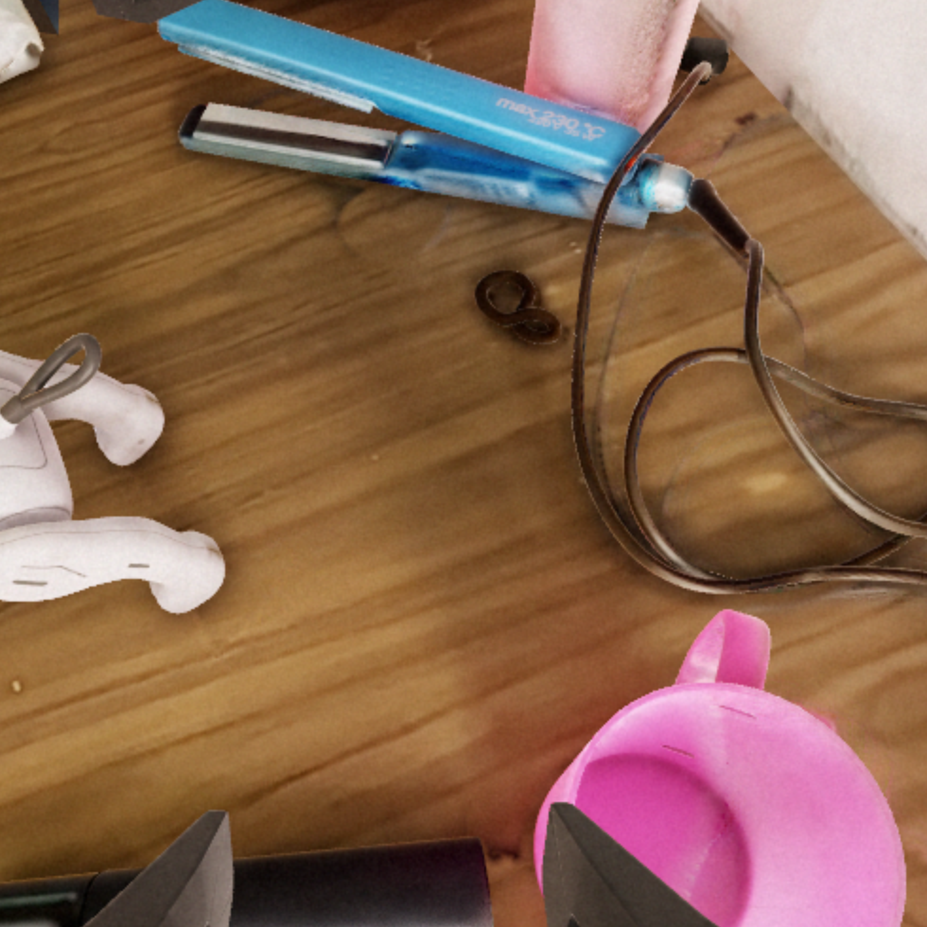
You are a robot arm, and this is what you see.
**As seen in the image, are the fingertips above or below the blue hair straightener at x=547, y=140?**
Below.

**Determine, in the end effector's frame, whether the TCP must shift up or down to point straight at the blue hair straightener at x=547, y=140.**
Up.

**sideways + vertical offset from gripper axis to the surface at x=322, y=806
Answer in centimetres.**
2.2 cm to the left; 12.7 cm down.

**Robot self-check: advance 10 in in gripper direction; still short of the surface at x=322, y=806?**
No.

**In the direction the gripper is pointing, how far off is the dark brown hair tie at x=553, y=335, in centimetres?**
30.1 cm.

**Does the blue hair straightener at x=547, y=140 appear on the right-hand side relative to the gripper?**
Yes.

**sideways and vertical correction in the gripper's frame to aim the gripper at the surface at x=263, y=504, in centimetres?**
5.2 cm to the left; 3.9 cm down.

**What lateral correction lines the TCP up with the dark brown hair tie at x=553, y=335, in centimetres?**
8.1 cm to the right.

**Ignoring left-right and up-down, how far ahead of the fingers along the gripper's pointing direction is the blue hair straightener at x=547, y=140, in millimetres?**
336 mm.

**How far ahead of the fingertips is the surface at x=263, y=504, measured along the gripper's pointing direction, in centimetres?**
24.9 cm.

